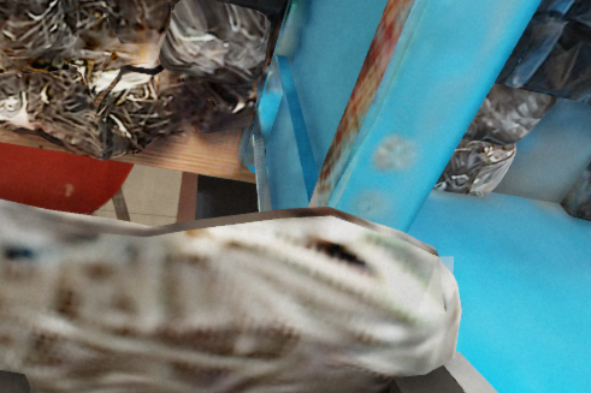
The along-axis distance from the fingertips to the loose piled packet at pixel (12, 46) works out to 0.235 m.
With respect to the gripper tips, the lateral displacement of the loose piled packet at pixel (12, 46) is 0.139 m to the left.
